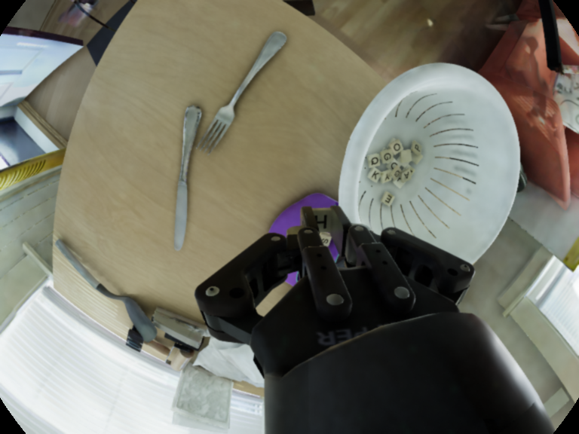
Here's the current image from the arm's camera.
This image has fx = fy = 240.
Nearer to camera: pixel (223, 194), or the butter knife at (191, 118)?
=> butter knife at (191, 118)
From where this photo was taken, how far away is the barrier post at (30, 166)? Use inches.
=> 16.8
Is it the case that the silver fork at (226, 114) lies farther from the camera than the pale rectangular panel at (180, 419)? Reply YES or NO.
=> NO
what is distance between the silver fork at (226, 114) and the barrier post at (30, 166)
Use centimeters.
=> 78.4
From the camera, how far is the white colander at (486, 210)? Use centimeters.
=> 25.1
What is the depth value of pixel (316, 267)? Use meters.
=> 0.092
